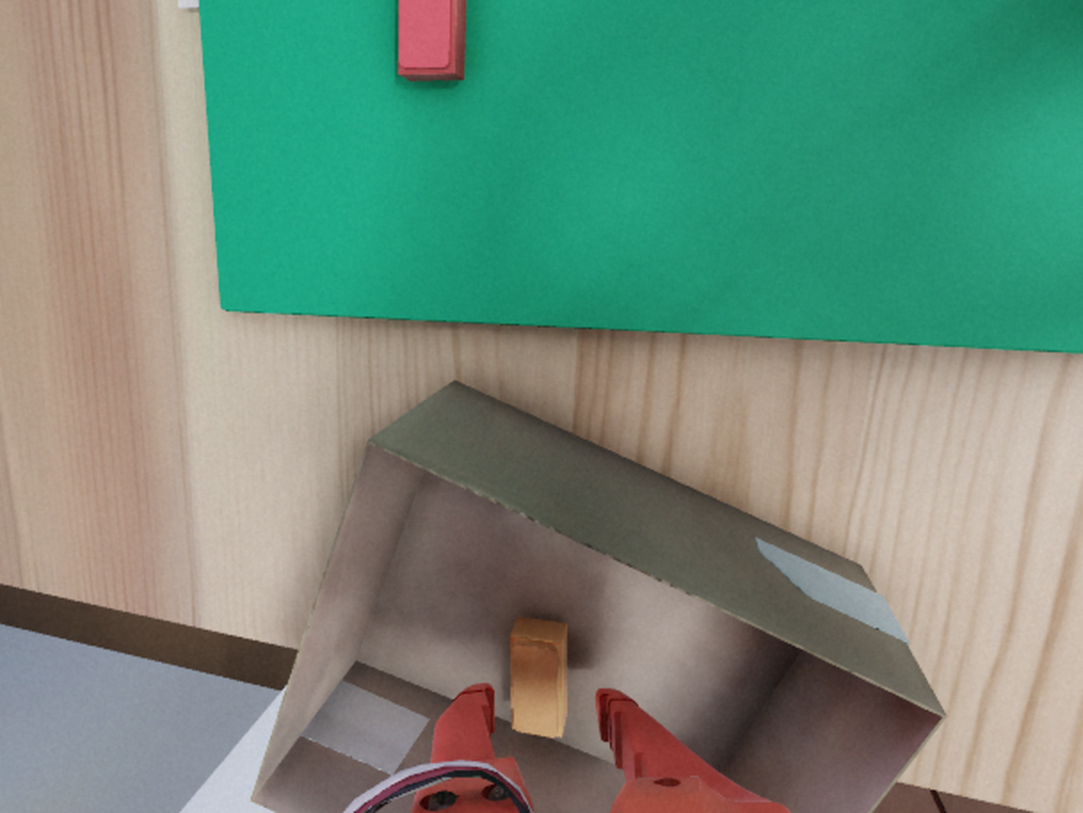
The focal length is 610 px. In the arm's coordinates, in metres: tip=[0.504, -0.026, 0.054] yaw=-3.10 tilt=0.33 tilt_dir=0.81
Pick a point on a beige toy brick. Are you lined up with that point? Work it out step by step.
Beige toy brick: at (545, 696)
Going straight down, the gripper lands at: (544, 680)
Gap right in the image ≈ 0.001 m
Gap up in the image ≈ -0.005 m
Image right, in the arm's axes = (cos(yaw), sin(yaw)) = (cos(-3.10), sin(-3.10)) = (-0.999, -0.042)
Image up, in the arm's axes = (-sin(yaw), cos(yaw)) = (0.042, -0.999)
Move = gap right × image right + gap up × image up = 0.001 × (-0.999, -0.042) + (-0.005) × (0.042, -0.999) = (-0.001, 0.005) m
New position = tip + move = (0.504, -0.026) + (-0.001, 0.005) = (0.503, -0.021) m
Length of the move = √((-0.001)² + 0.005²) = 0.005 m
Lined up (within 0.02 m)? 0.005 < 0.02, so yes
